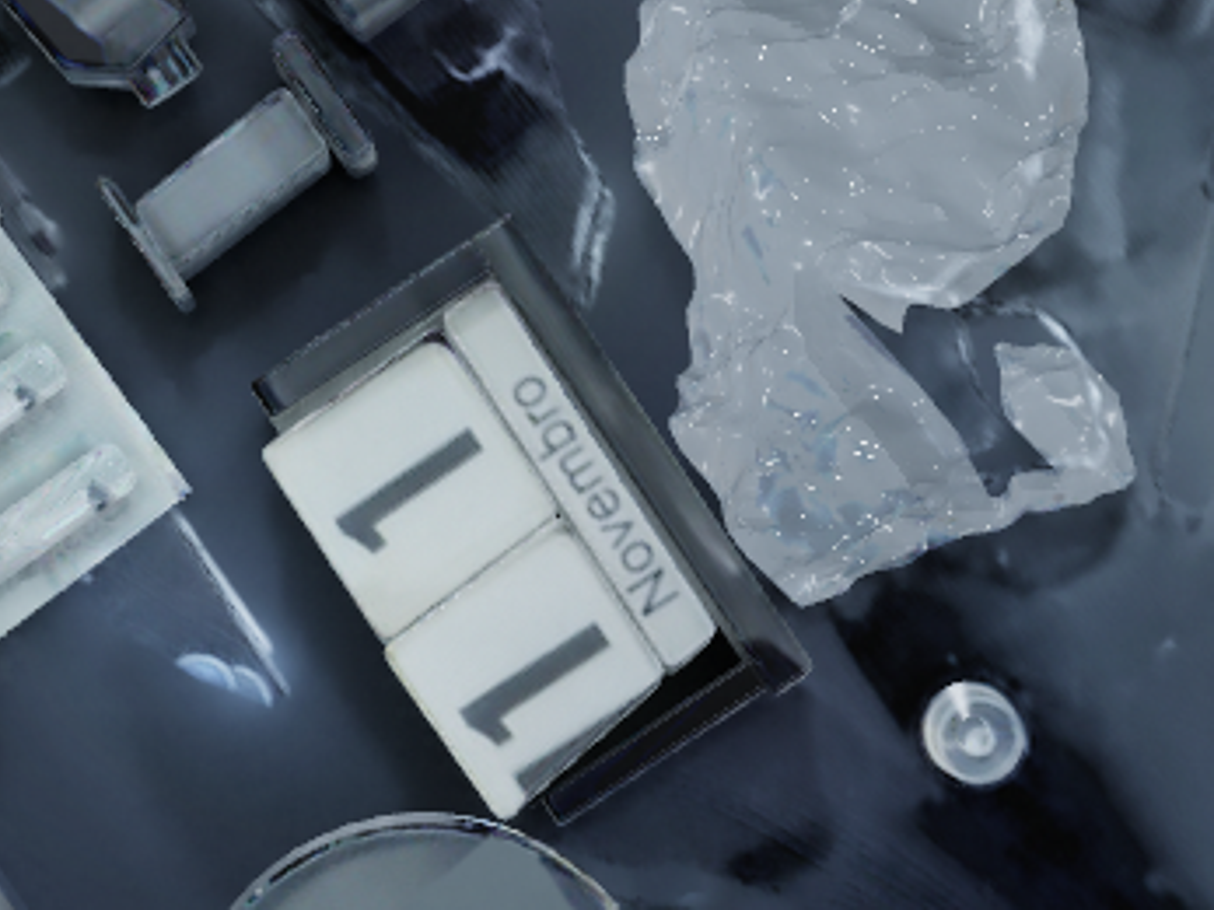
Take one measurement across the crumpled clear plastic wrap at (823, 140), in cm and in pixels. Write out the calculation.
Real span ≈ 11.6 cm
Endpoints: (637, 174), (1087, 93)
Apparent span = √((1087 - 637)² + (174 - 93)²) = 457 px
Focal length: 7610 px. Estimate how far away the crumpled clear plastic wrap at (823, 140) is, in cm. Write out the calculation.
Distance = focal length × real span / apparent span = 7610 × 11.6 / 457 = 193.2 cm
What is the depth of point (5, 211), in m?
1.983
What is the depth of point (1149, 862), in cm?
194.6
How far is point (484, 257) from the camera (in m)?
1.902
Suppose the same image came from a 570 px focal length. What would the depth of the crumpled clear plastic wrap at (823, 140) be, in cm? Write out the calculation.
Distance = focal length × real span / apparent span = 570 × 11.6 / 457 = 14.5 cm
